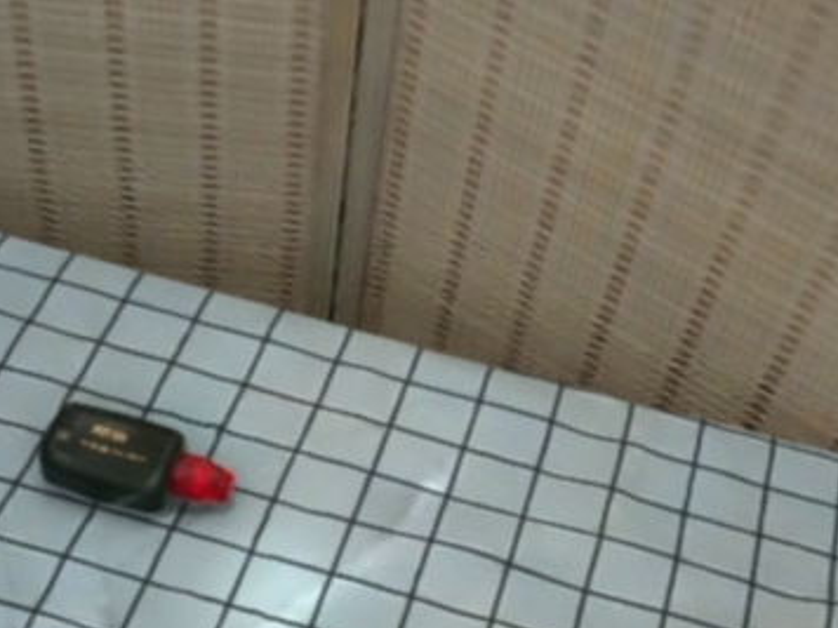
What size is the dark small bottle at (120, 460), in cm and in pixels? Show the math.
Actual span: about 7.4 cm
Opposite edges: (44, 435), (169, 477)
Apparent span = sqrt((169 - 44)^2 + (477 - 435)^2) = 132 px
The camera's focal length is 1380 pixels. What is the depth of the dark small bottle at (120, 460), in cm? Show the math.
Depth = focal length * actual span / apparent span = 1380 * 7.4 / 132 = 77.4 cm
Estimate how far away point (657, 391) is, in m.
1.042
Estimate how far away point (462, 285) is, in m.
1.093
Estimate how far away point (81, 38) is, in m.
0.981
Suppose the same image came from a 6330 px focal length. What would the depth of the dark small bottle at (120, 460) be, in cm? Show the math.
Depth = focal length * actual span / apparent span = 6330 * 7.4 / 132 = 354.9 cm
